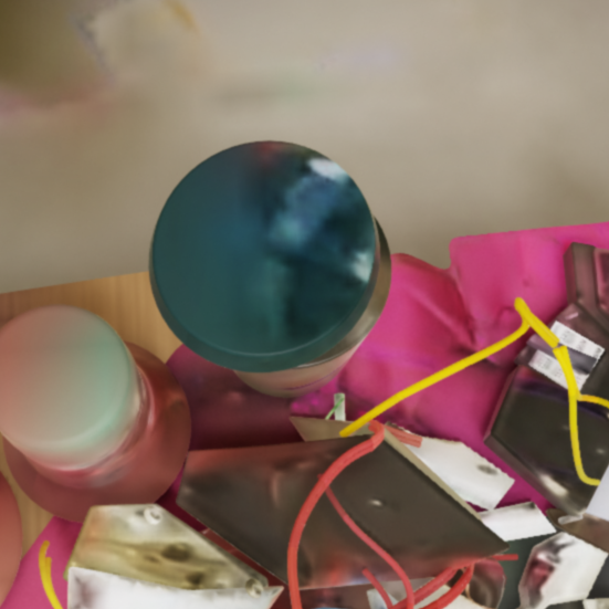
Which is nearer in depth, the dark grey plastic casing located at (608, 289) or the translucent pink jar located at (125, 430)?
I'd say the translucent pink jar.
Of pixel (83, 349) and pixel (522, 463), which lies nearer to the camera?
Pixel (83, 349) is nearer the lens.
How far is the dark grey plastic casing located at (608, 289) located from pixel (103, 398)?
Roughly 30.1 cm in a straight line.
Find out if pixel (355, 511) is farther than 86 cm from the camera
no
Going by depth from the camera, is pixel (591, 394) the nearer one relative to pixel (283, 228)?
no
